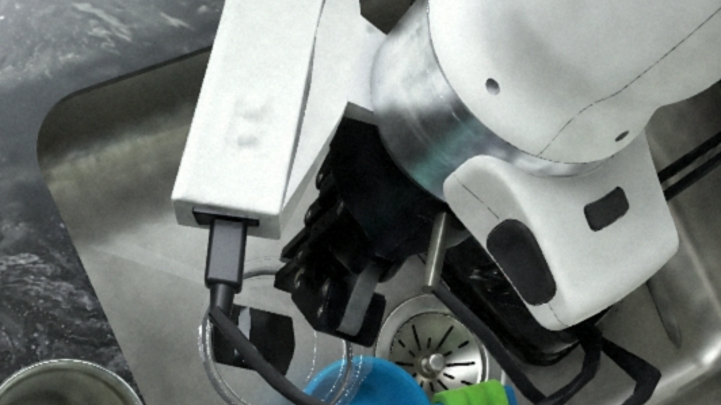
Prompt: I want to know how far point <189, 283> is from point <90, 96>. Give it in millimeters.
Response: 177

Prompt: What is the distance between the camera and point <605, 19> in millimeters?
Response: 308

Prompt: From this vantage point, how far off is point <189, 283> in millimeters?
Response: 839

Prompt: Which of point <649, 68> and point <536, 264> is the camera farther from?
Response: point <536, 264>

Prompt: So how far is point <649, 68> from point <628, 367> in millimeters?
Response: 158

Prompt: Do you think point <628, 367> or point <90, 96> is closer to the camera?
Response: point <628, 367>

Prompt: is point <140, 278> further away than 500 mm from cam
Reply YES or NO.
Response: YES.

